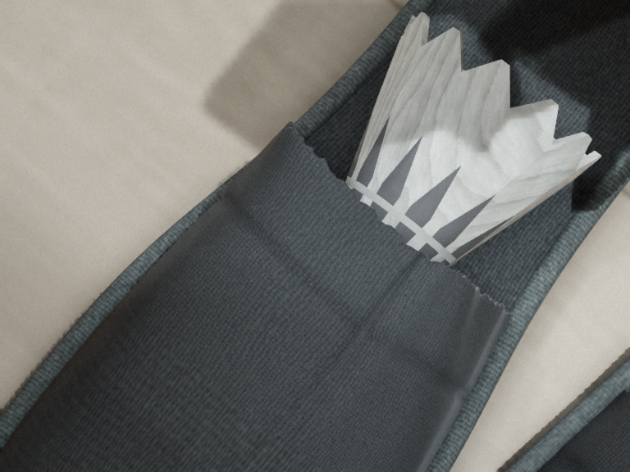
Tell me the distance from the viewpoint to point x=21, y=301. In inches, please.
Measured from the camera, point x=21, y=301 is 25.7 inches away.

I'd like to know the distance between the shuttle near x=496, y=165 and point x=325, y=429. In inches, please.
Taking depth into account, the shuttle near x=496, y=165 and point x=325, y=429 are 3.3 inches apart.

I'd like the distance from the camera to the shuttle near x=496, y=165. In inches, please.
The shuttle near x=496, y=165 lies at roughly 23.8 inches from the camera.

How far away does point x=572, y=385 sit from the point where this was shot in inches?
Measured from the camera, point x=572, y=385 is 25.7 inches away.

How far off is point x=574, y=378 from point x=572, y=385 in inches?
The vector from point x=572, y=385 to point x=574, y=378 has a length of 0.1 inches.

